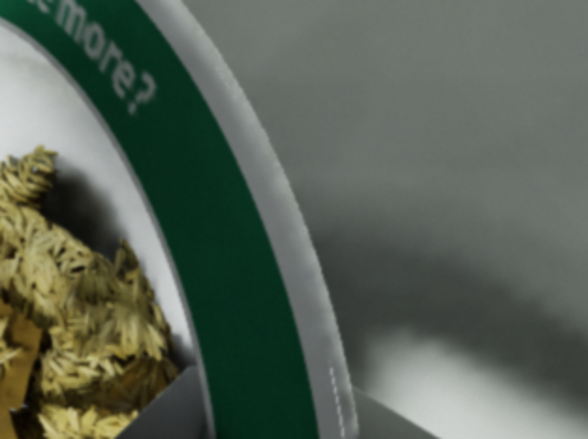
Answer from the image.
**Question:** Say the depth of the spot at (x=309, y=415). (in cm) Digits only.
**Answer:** 7.2

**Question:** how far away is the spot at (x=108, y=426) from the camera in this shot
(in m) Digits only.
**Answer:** 0.132

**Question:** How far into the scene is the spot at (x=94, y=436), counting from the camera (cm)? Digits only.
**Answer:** 13.6

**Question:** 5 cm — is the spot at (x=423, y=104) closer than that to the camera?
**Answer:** No

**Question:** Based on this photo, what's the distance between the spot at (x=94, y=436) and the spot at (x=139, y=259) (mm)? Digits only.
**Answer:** 41

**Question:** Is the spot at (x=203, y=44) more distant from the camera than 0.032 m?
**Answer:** Yes

